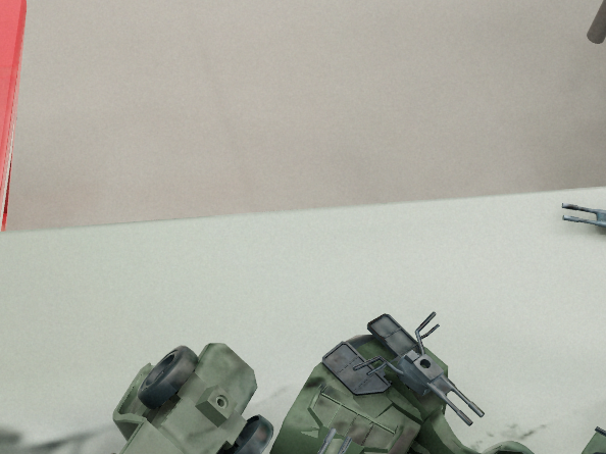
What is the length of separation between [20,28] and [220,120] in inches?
24.26

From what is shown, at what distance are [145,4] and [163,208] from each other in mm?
283

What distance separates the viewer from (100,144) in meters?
2.82

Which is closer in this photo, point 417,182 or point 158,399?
point 158,399

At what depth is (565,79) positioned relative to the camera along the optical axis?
3.04 metres

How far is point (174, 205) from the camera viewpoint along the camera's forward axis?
2.80 metres

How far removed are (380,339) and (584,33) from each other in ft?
4.62

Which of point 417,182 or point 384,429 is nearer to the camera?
point 384,429

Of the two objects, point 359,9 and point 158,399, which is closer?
point 158,399

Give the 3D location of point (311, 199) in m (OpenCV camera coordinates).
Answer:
(0.009, -0.029, 2.847)

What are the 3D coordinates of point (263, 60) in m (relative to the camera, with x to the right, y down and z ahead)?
(-0.043, -0.182, 2.952)

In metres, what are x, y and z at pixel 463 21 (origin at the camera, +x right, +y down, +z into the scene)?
(0.182, -0.232, 3.062)

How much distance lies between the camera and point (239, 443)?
1675 mm

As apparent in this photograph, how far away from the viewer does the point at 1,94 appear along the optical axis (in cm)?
223.5

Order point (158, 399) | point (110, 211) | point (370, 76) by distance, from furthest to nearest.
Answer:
point (370, 76)
point (110, 211)
point (158, 399)

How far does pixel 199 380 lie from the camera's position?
5.477ft

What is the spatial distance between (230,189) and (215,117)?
0.10m

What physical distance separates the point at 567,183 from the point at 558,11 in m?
0.26

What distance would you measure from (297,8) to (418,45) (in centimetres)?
14.2

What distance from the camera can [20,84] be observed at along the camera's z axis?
2847 millimetres

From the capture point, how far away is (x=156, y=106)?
2874 mm

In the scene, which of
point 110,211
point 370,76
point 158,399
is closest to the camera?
point 158,399

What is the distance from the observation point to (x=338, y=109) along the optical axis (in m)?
2.93
